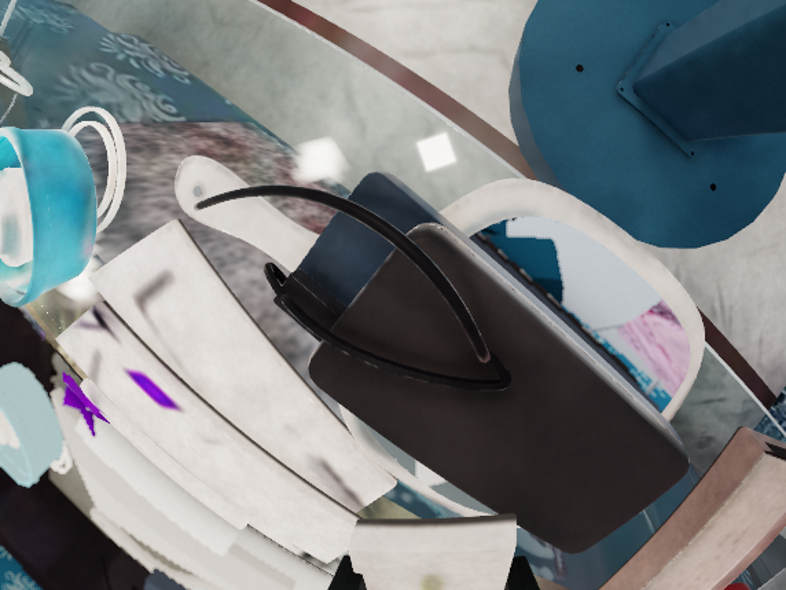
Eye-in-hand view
The arm's lateral step to align the jaws with the pinkish beige container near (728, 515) is 15.2 cm right.
The gripper-frame move from the fingertips to the blue jar near (47, 212) is 18.1 cm left, 12.8 cm up and 2.8 cm forward.
Looking through the wrist camera, the vertical separation between the gripper's forward line and the black cable near (418, 374) is 6.8 cm up.
To be level with the pinkish beige container, the gripper must still advance 5.1 cm.
The lateral offset of the black cable near (418, 374) from the gripper fingertips is 0.4 cm left.
The axial distance from the jaws to the black cable near (418, 374) is 0.8 cm.
